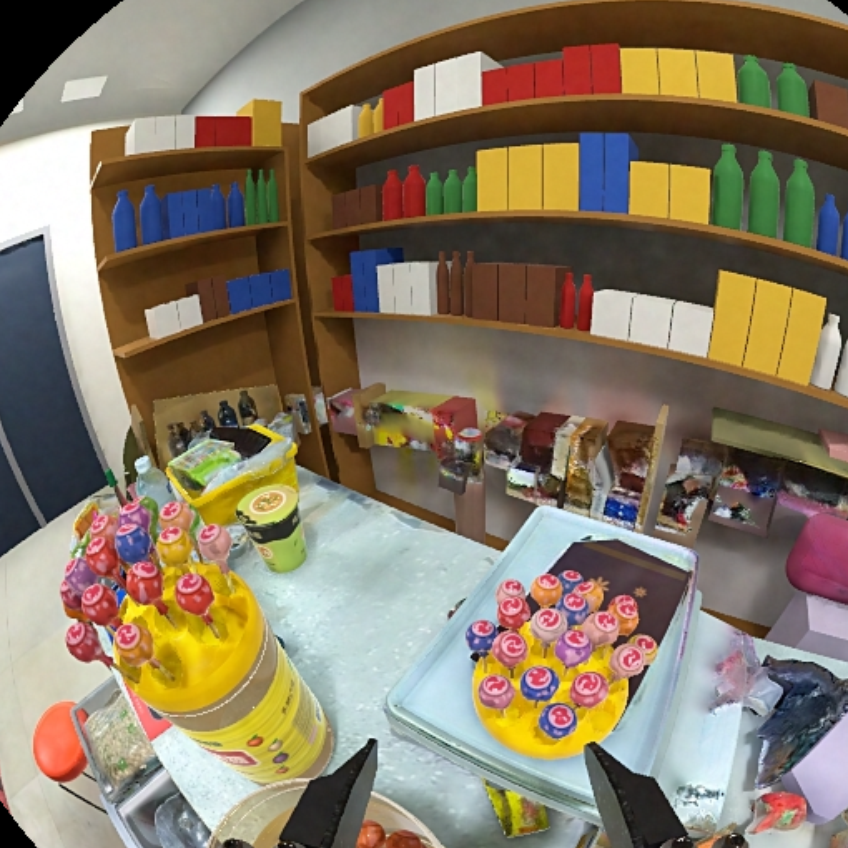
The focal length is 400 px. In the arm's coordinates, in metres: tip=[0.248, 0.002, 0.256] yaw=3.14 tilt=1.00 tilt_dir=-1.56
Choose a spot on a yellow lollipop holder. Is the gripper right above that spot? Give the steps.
Yellow lollipop holder: pixel (534, 674)
Going straight down, the gripper lands at: (481, 831)
Gap right in the picture ~ 0.035 m
Gap up in the picture ~ 0.077 m
Picture right, in the arm's axes = (cos(yaw), sin(yaw)) = (cos(3.14), sin(3.14)) = (-1.000, 0.002)
Picture up, in the arm's axes = (-sin(yaw), cos(yaw)) = (-0.002, -1.000)
Move = gap right * picture right + gap up * picture up = 0.035 * (-1.000, 0.002) + 0.077 * (-0.002, -1.000) = (-0.035, -0.077) m
Target = tip + move = (0.248, 0.002) + (-0.035, -0.077) = (0.213, -0.075) m
Distance to move = sqrt((-0.035)**2 + (-0.077)**2) = 0.085 m
Lined up (within 0.02 m)? 0.085 >= 0.02, so no
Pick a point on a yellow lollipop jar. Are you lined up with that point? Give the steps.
Yellow lollipop jar: pixel (286, 730)
Going straight down, the gripper lands at: (481, 831)
Gap right in the picture ~ -0.167 m
Gap up in the picture ~ 0.057 m
Picture right, in the arm's axes = (cos(yaw), sin(yaw)) = (cos(3.14), sin(3.14)) = (-1.000, 0.002)
Picture up, in the arm's axes = (-sin(yaw), cos(yaw)) = (-0.002, -1.000)
Move = gap right * picture right + gap up * picture up = -0.167 * (-1.000, 0.002) + 0.057 * (-0.002, -1.000) = (0.167, -0.057) m
Target = tip + move = (0.248, 0.002) + (0.167, -0.057) = (0.415, -0.055) m
Distance to move = sqrt(0.167**2 + (-0.057)**2) = 0.176 m
Lined up (within 0.02 m)? 0.176 >= 0.02, so no
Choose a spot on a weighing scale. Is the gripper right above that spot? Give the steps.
Weighing scale: pixel (448, 697)
Going straight down, the gripper lands at: (481, 831)
Gap right in the picture ~ -0.029 m
Gap up in the picture ~ 0.110 m
Picture right, in the arm's axes = (cos(yaw), sin(yaw)) = (cos(3.14), sin(3.14)) = (-1.000, 0.002)
Picture up, in the arm's axes = (-sin(yaw), cos(yaw)) = (-0.002, -1.000)
Move = gap right * picture right + gap up * picture up = -0.029 * (-1.000, 0.002) + 0.110 * (-0.002, -1.000) = (0.029, -0.110) m
Target = tip + move = (0.248, 0.002) + (0.029, -0.110) = (0.277, -0.108) m
Distance to move = sqrt(0.029**2 + (-0.110)**2) = 0.114 m
Lined up (within 0.02 m)? 0.114 >= 0.02, so no
